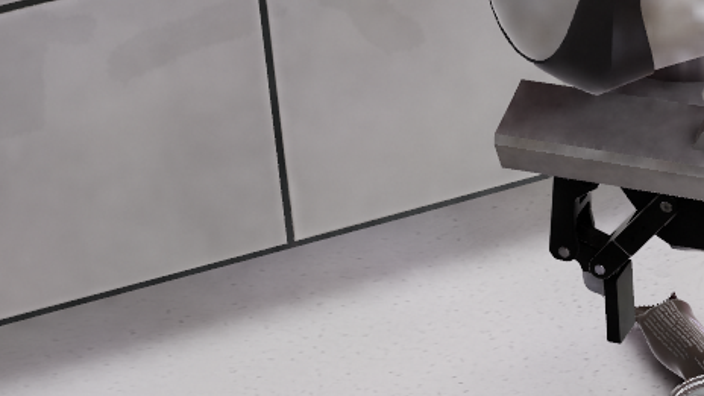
Which sits further from the lens, pixel (x=542, y=205) or pixel (x=645, y=111)? Answer: Pixel (x=542, y=205), by depth.
What's the depth to the dark brown snack bar at (x=675, y=339) (metres)? No need to be exact. Answer: 1.8 m from the camera.
camera to pixel (x=196, y=149) distance pls
In metres, please. No need to be exact. Answer: It's roughly 1.9 m from the lens.
How far does pixel (x=545, y=342) lie from the point of view of this shot (metres)? No need to be exact. Answer: Approximately 1.8 m.
Compute the norm of the vector from pixel (x=645, y=111) to the dark brown snack bar at (x=675, y=339). In metres, please. No need to be exact. Answer: Estimated: 0.4 m.
